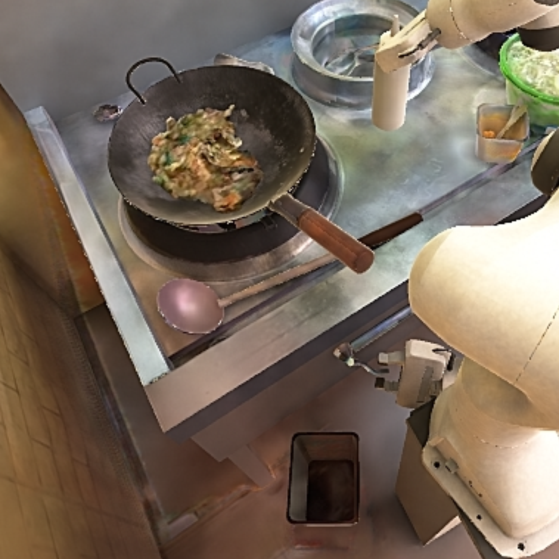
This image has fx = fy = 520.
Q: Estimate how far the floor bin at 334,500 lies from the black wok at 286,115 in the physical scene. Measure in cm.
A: About 97.0cm
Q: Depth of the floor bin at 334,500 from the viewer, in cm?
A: About 138.4cm
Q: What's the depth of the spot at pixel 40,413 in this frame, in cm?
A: About 114.7cm
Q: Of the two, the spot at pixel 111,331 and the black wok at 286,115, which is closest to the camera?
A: The black wok at 286,115
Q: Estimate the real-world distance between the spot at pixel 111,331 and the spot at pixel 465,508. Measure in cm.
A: About 130.7cm
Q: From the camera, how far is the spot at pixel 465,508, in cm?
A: About 66.8cm
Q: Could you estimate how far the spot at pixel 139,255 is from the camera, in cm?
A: About 96.7cm
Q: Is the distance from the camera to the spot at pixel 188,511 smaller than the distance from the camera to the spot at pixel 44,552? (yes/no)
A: No
